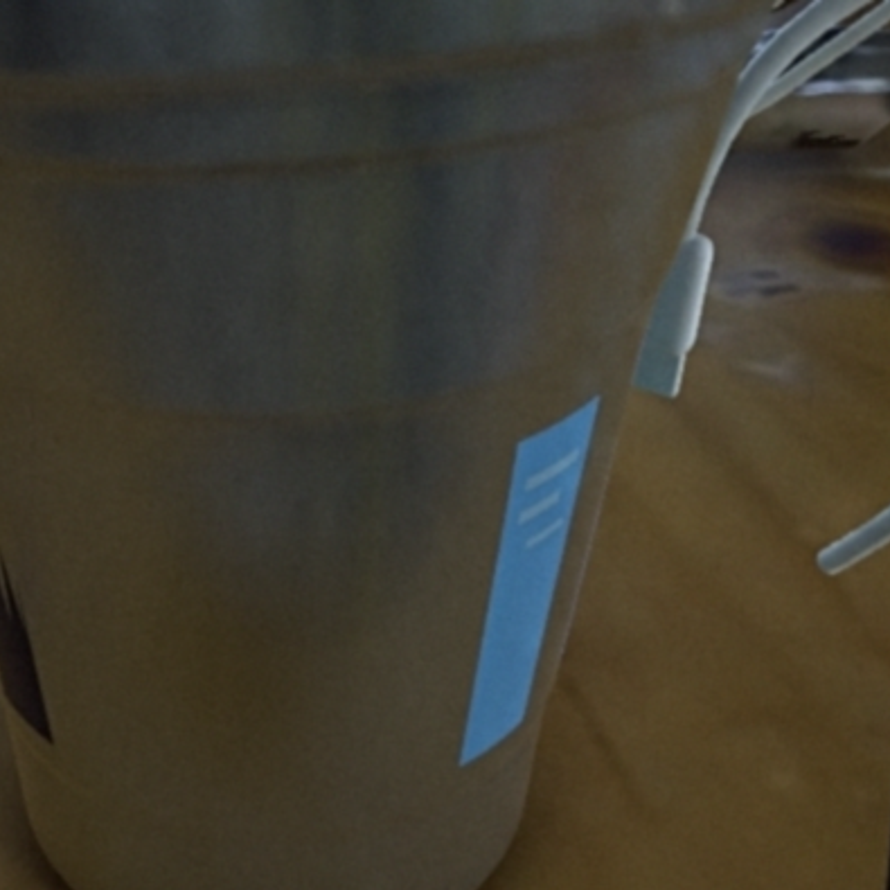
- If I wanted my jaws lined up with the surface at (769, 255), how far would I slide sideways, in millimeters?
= right: 99
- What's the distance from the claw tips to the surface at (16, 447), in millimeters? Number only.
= 41
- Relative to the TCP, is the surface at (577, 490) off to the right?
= Yes.
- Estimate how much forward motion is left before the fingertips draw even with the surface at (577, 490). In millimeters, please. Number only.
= 44
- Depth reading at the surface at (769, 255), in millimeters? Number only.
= 333
